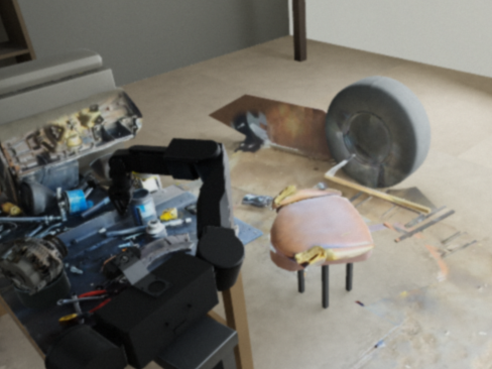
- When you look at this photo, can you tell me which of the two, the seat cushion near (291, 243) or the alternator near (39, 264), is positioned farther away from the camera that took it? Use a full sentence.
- Depth comparison of the seat cushion near (291, 243) and the alternator near (39, 264): the farther is the seat cushion.
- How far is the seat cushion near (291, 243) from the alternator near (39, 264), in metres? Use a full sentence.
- The estimated distance from the alternator near (39, 264) to the seat cushion near (291, 243) is 1.05 metres.
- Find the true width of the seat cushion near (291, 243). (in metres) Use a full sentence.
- The seat cushion near (291, 243) is approximately 0.42 metres in width.
